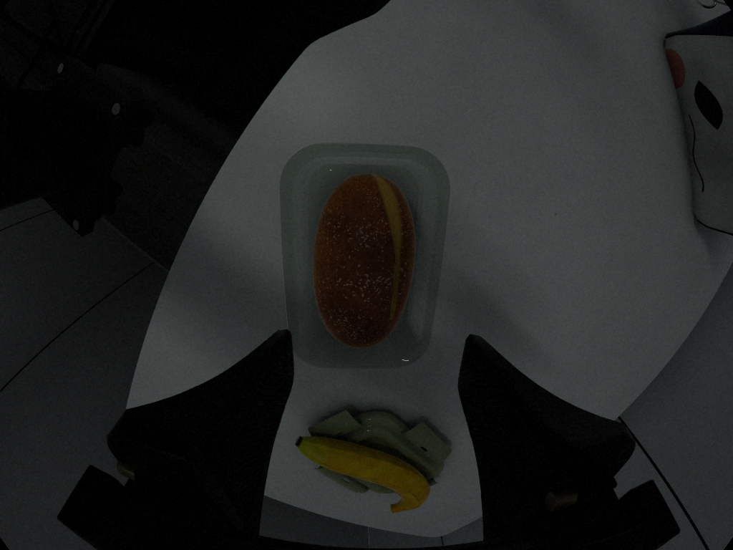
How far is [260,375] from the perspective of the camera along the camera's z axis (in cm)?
8.1

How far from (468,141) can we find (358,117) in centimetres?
7.8

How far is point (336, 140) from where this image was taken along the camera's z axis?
0.195m

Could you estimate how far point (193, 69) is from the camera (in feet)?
1.808

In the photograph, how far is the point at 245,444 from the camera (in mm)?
67

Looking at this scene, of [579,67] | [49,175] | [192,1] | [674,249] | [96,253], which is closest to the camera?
[49,175]

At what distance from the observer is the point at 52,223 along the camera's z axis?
2.079 feet

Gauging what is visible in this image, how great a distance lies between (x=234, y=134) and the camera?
845 millimetres

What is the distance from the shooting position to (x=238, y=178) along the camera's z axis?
201 mm

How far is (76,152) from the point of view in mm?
140

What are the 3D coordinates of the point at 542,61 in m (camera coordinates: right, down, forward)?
(0.135, -0.164, 0.171)

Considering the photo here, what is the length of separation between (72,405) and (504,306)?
0.781m

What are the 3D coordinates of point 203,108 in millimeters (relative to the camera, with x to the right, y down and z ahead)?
(-445, -455, 685)

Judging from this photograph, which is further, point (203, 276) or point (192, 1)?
point (192, 1)

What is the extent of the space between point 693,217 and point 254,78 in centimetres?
88.6

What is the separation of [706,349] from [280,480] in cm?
67.6

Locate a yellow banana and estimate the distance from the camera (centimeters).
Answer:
(325, 450), 25.1 centimeters

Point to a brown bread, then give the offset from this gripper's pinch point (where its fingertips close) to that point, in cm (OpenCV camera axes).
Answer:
(347, 266), offset (-1.5, -3.5, 5.8)

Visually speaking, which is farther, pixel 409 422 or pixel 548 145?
pixel 409 422
